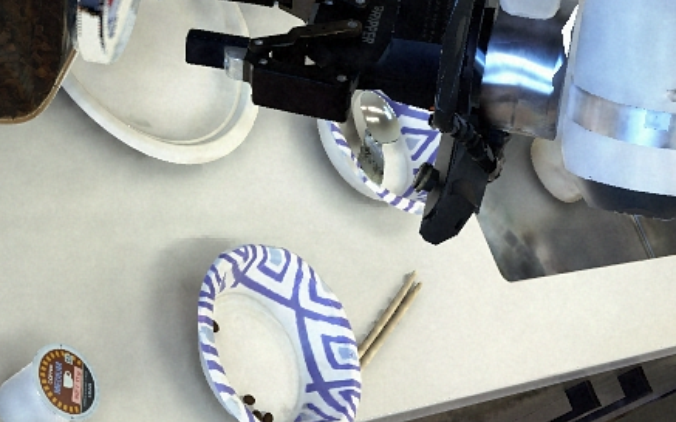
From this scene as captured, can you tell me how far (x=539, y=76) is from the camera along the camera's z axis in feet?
3.622

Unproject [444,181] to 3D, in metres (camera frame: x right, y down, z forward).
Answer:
(0.064, -0.018, 1.161)

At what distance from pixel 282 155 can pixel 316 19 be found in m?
0.299

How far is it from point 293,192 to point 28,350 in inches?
12.74

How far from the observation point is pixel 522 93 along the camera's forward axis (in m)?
1.110

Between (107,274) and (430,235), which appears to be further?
(107,274)

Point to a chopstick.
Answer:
(378, 330)

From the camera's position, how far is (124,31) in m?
1.185

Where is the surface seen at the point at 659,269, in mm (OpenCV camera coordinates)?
(303, 55, 1810)

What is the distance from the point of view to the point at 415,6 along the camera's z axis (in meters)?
1.134

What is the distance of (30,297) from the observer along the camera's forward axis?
1209 millimetres

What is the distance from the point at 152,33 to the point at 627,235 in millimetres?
880

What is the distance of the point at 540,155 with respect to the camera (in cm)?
205.3

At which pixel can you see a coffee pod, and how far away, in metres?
(36, 394), 1.123 metres

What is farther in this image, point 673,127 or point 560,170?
point 560,170

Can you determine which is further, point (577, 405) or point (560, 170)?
point (560, 170)

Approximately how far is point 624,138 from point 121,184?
425mm

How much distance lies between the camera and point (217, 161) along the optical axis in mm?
1404

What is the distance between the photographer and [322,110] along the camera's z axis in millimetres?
1111

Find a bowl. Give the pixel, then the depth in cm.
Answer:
[294, 337], 136.5 cm

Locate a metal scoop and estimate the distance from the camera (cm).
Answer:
(382, 124), 156.5 cm
